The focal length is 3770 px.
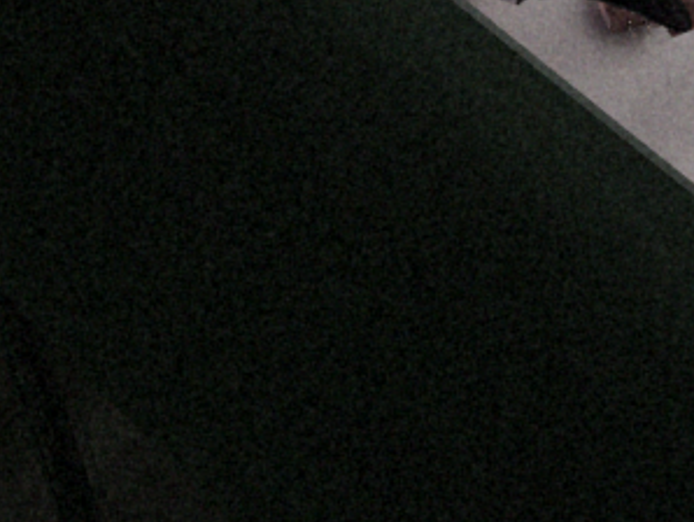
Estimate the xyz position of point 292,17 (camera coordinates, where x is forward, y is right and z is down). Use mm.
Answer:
(2115, -31, -136)

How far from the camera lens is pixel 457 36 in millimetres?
1924

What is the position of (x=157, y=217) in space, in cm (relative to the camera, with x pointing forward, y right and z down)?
(258.6, -13.0, -3.0)

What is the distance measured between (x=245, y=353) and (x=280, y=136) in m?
0.37

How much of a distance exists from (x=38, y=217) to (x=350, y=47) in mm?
793

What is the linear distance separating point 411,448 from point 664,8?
51.2 cm

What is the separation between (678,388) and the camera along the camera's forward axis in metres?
1.99

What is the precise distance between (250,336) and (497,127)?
2.129 feet

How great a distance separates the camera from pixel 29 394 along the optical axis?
3220mm

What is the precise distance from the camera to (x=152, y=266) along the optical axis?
2.67m

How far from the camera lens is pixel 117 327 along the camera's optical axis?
9.291 feet

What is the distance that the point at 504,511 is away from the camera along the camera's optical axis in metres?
2.38

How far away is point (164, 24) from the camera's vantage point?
2314mm

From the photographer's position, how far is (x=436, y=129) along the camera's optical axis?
2.04m

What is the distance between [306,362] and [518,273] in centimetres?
45.6

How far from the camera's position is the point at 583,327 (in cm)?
205.2

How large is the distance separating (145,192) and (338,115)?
434 millimetres

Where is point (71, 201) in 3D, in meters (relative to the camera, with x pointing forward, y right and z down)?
(2.727, -0.199, -0.043)
